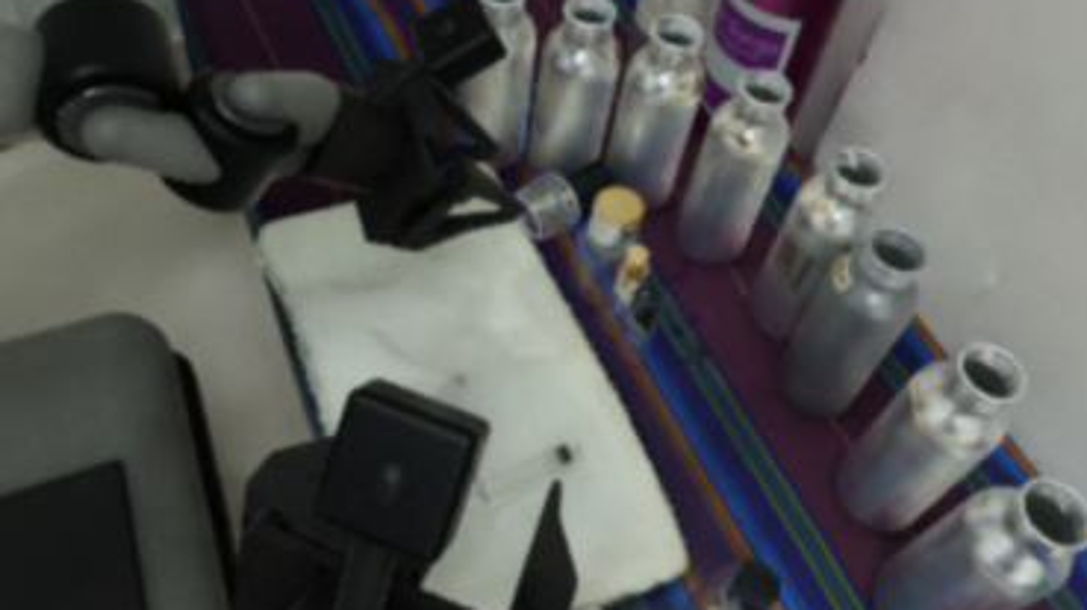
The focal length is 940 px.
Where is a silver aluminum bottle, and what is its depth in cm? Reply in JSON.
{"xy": [849, 346], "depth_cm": 55.6}
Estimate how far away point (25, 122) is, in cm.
42.4
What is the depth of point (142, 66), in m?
0.425
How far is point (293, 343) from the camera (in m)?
0.616
